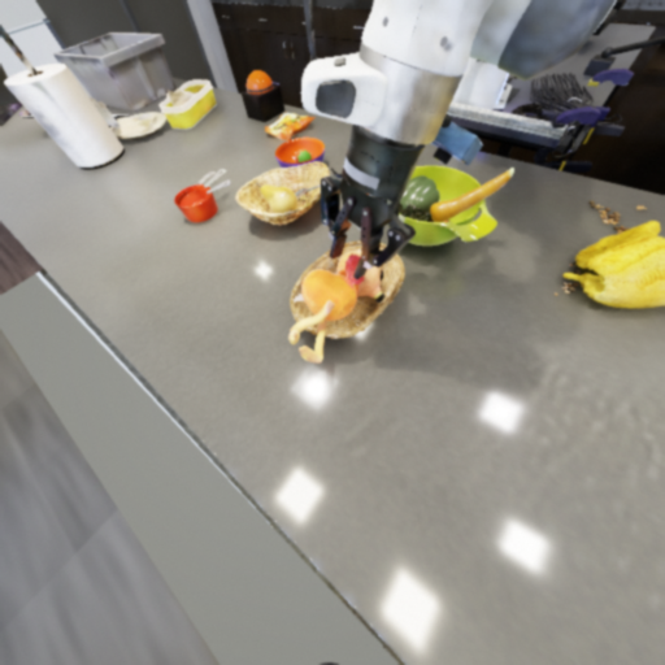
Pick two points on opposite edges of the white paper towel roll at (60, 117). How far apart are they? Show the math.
Actual span ≈ 15.5 cm
Opposite edges: (46, 131), (86, 95)
Span in the image = √((86 − 46)² + (131 − 95)²) = 54 px
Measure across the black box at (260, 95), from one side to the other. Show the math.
Actual span ≈ 13.6 cm
Opposite edges: (242, 101), (280, 90)
Span in the image = √((280 − 242)² + (101 − 90)²) = 40 px
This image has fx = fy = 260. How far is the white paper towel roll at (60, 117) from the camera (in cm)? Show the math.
Distance = focal length × actual span ÷ span in the image = 260 × 15.5 ÷ 54 = 74.6 cm
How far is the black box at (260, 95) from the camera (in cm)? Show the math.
Distance = focal length × actual span ÷ span in the image = 260 × 13.6 ÷ 40 = 88.4 cm
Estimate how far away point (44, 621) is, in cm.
99.2
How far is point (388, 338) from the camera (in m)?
0.453
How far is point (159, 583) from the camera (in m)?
1.019
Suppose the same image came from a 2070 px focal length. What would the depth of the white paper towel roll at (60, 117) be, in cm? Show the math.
Distance = focal length × actual span ÷ span in the image = 2070 × 15.5 ÷ 54 = 594.2 cm
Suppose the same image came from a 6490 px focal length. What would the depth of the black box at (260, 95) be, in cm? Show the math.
Distance = focal length × actual span ÷ span in the image = 6490 × 13.6 ÷ 40 = 2206.6 cm
